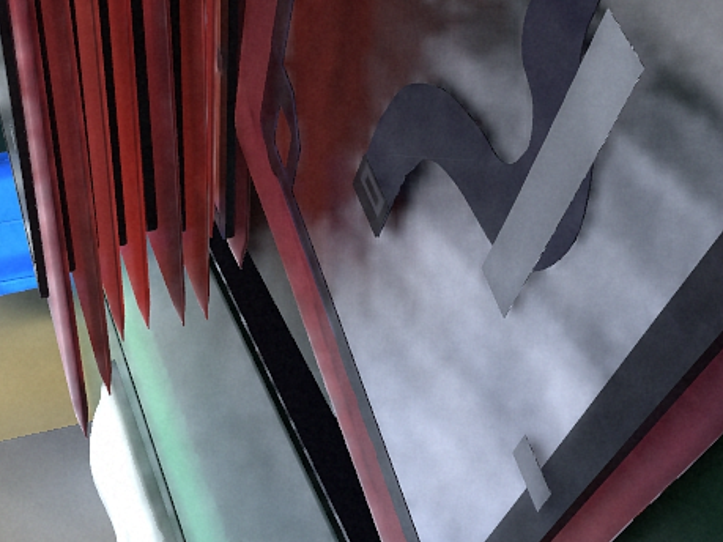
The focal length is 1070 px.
Q: which one closer to camera, the spot at pixel x=356, y=308 or the spot at pixel x=465, y=418?
A: the spot at pixel x=465, y=418
Q: Is it the spot at pixel x=687, y=185 or the spot at pixel x=140, y=19 that's farther from the camera?
A: the spot at pixel x=140, y=19
Q: Can you tell how far the spot at pixel x=411, y=197 is from the camera in centimetres?
A: 20.8 centimetres
Q: How far into the scene is the spot at pixel x=460, y=259, counting from the camera in centimetres?
A: 19.1 centimetres
Q: what is distance of the spot at pixel x=317, y=48 to the camera
Use centimetres.
A: 24.7 centimetres
